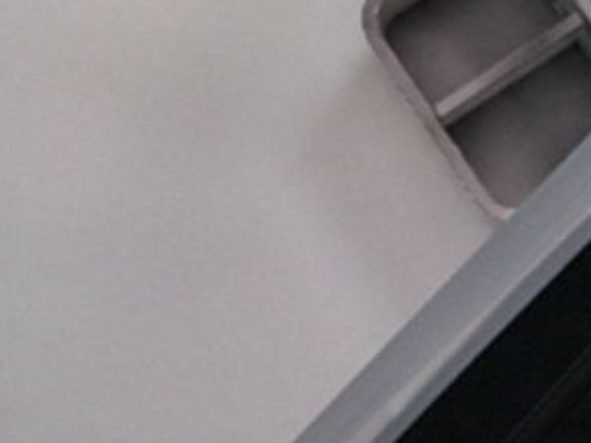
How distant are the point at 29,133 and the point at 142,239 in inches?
4.76

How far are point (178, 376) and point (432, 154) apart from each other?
0.844 feet

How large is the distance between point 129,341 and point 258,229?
0.131 meters

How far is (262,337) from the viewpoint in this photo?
2.036 metres

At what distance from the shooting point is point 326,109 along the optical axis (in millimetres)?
2046

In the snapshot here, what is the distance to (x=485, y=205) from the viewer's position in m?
1.946

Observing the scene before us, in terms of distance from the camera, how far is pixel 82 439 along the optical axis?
2.039m

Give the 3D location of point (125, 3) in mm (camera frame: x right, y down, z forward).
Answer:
(-131, -170, 2062)

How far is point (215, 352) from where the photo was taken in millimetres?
2037

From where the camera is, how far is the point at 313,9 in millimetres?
2052

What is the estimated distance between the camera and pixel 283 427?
203.0 centimetres

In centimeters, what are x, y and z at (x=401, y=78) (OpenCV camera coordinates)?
(7.8, -10.5, 195.7)

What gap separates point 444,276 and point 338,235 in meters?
0.086

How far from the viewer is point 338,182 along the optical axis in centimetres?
204.1

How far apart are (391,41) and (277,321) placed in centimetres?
23.1

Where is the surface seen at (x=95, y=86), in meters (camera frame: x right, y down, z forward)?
(-0.155, -0.104, 2.059)

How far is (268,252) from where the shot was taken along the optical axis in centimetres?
204.0
